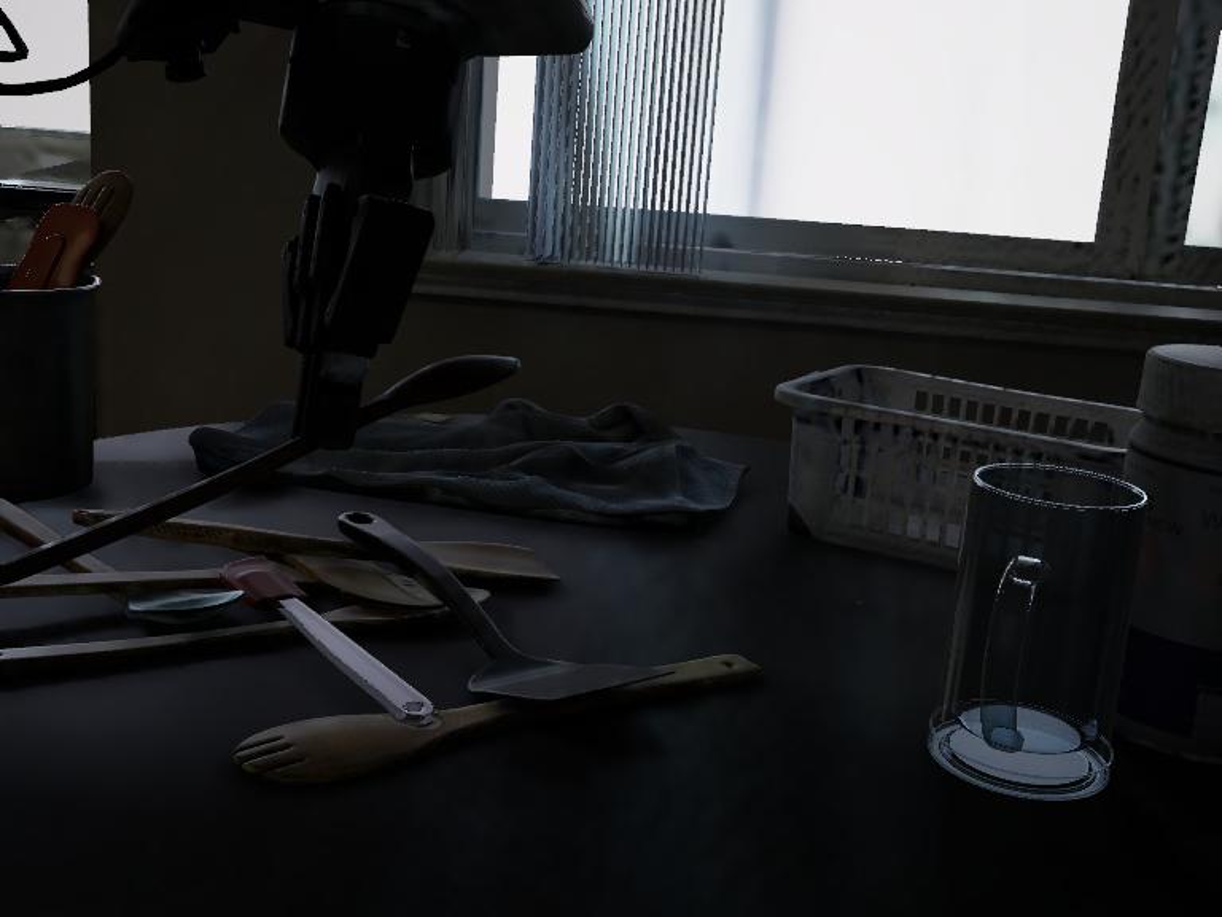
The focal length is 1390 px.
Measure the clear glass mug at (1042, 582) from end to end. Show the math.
Physical size ≈ 17.1 cm
Edge pixels: (1013, 795), (1059, 466)
Size in the image = √((1059 − 1013)² + (795 − 466)²) = 332 px
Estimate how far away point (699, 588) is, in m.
0.957
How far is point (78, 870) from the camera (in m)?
0.563
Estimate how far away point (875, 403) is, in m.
1.212
